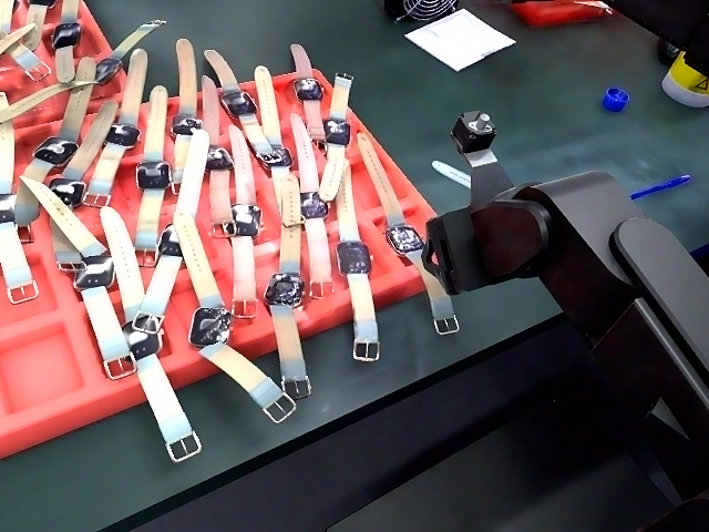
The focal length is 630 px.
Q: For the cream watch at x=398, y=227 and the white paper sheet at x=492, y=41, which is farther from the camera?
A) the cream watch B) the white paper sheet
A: B
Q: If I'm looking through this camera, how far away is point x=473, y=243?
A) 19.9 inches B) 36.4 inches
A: A
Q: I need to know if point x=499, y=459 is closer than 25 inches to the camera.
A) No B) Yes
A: A
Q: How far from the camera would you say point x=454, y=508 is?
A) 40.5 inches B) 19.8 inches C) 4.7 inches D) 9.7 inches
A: A
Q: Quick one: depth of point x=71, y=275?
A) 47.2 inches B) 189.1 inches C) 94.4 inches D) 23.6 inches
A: D
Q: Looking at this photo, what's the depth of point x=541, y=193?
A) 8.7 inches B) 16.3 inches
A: B
